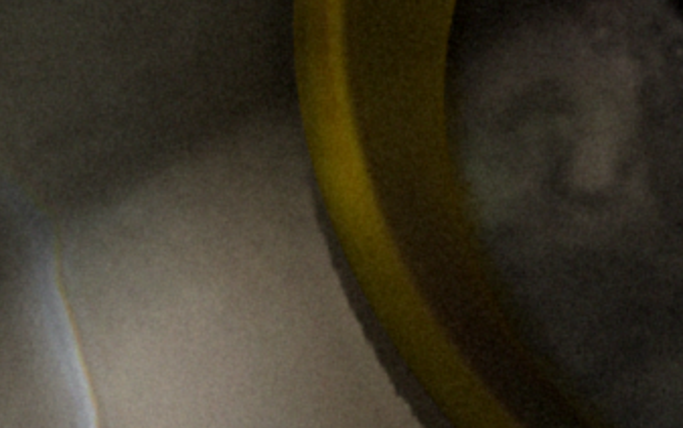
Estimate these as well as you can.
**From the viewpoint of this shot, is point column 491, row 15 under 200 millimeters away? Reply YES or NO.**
NO

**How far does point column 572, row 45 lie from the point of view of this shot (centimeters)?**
34.1 centimeters

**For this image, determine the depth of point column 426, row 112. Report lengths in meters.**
0.331 meters

